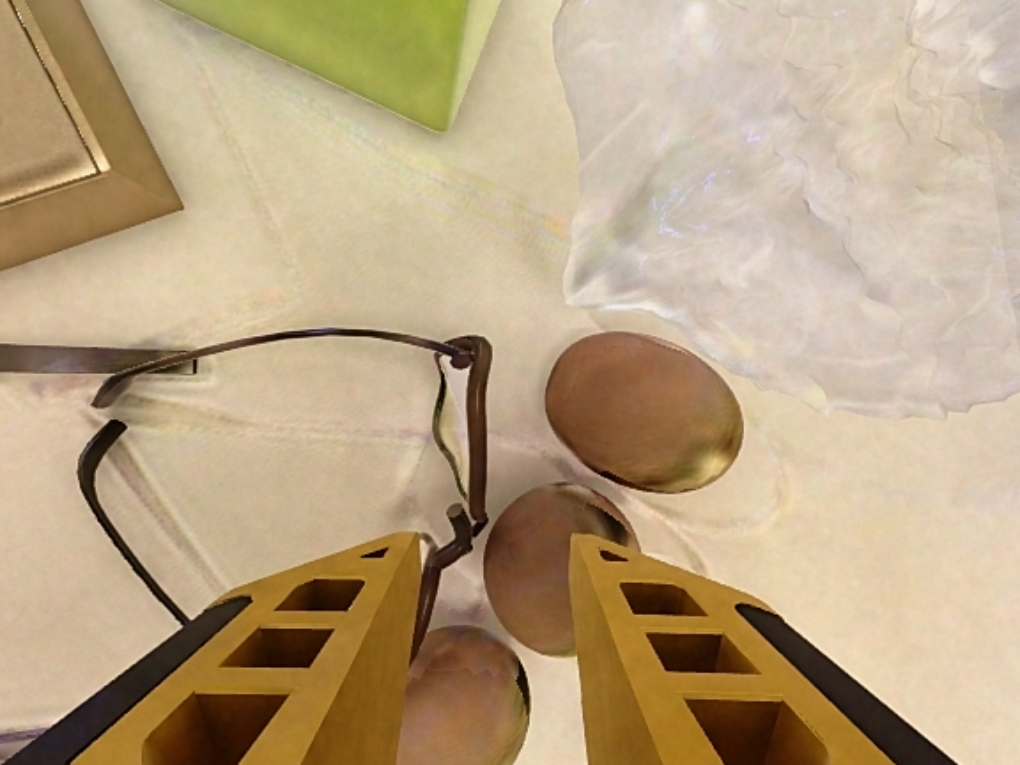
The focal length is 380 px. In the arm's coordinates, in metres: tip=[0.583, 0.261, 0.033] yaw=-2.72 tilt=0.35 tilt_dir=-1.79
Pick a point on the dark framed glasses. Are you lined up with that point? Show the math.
Dark framed glasses: pixel (459, 360)
Going straight down, the gripper lands at: (470, 479)
Offset right in the image ≈ -0.005 m
Offset up in the image ≈ 0.041 m
Image right, in the arm's axes = (cos(yaw), sin(yaw)) = (cos(-2.72), sin(-2.72)) = (-0.912, -0.409)
Image up, in the arm's axes = (-sin(yaw), cos(yaw)) = (0.409, -0.912)
Move = offset right × image right + offset up × image up = -0.005 × (-0.912, -0.409) + 0.041 × (0.409, -0.912) = (0.021, -0.035) m
Target = tip + move = (0.583, 0.261) + (0.021, -0.035) = (0.604, 0.226) m
Distance to move = √(0.021² + (-0.035)²) = 0.041 m
Lined up (within 0.02 m)? 0.041 ≥ 0.02, so no
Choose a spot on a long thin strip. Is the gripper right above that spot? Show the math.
Long thin strip: pixel (23, 355)
Going straight down, the gripper lands at: (470, 479)
Offset right in the image ≈ -0.151 m
Offset up in the image ≈ 0.040 m
Image right, in the arm's axes = (cos(yaw), sin(yaw)) = (cos(-2.72), sin(-2.72)) = (-0.912, -0.409)
Image up, in the arm's axes = (-sin(yaw), cos(yaw)) = (0.409, -0.912)
Move = offset right × image right + offset up × image up = -0.151 × (-0.912, -0.409) + 0.040 × (0.409, -0.912) = (0.154, 0.025) m
Target = tip + move = (0.583, 0.261) + (0.154, 0.025) = (0.737, 0.286) m
Distance to move = √(0.154² + 0.025²) = 0.156 m
Lined up (within 0.02 m)? 0.156 ≥ 0.02, so no
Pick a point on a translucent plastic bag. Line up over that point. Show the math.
Translucent plastic bag: pixel (891, 144)
Going straight down, the gripper lands at: (470, 479)
Offset right in the image ≈ 0.136 m
Offset up in the image ≈ 0.112 m
Image right, in the arm's axes = (cos(yaw), sin(yaw)) = (cos(-2.72), sin(-2.72)) = (-0.912, -0.409)
Image up, in the arm's axes = (-sin(yaw), cos(yaw)) = (0.409, -0.912)
Move = offset right × image right + offset up × image up = 0.136 × (-0.912, -0.409) + 0.112 × (0.409, -0.912) = (-0.078, -0.158) m
Target = tip + move = (0.583, 0.261) + (-0.078, -0.158) = (0.505, 0.103) m
Distance to move = √((-0.078)² + (-0.158)²) = 0.176 m
Lined up before the move (within 0.02 m)? 0.176 ≥ 0.02, so no
